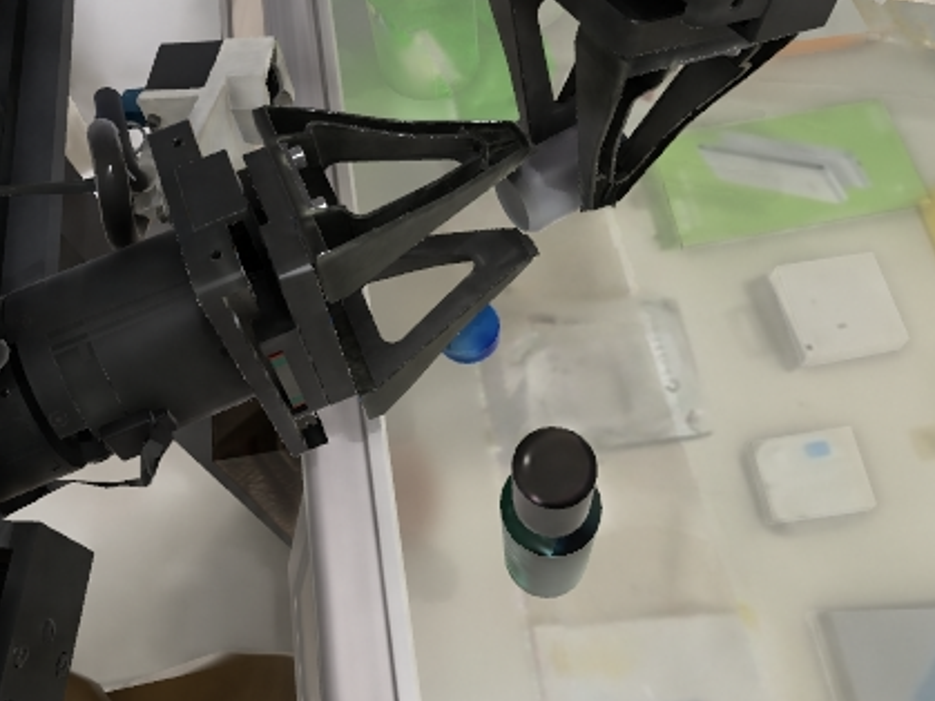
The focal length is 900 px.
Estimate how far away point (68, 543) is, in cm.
24.7
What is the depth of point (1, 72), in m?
0.440
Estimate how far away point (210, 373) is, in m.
0.253
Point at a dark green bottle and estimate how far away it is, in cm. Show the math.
Location: (558, 577)
Opposite edges: (502, 533), (593, 545)
Size in pixels = √((593 - 502)² + (545 - 533)²) = 92 px
Real size ≈ 2.6 cm
Depth = focal length × real size / size in pixels = 900 × 2.6 / 92 = 25.4 cm
